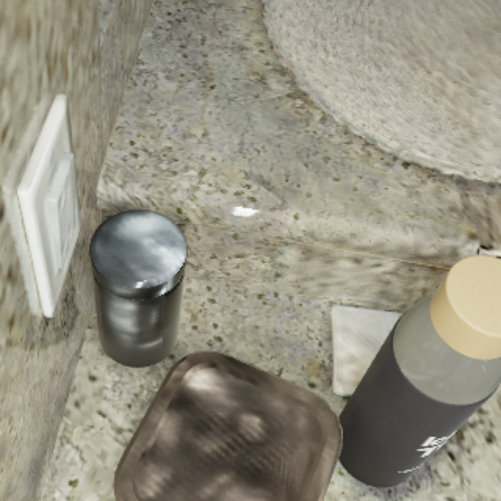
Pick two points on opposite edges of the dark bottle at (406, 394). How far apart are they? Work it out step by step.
Real size ≈ 6.5 cm
Opposite edges: (369, 368), (455, 430)
Apparent size = √((455 − 369)² + (430 − 368)²) = 106 px
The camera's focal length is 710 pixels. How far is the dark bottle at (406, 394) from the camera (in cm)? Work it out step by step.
Depth = focal length × real size ÷ apparent size = 710 × 6.5 ÷ 106 = 43.5 cm
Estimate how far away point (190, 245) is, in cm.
59.2
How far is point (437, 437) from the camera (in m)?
0.46
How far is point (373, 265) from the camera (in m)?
0.59
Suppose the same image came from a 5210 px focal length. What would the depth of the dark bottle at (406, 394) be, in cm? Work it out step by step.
Depth = focal length × real size ÷ apparent size = 5210 × 6.5 ÷ 106 = 319.5 cm
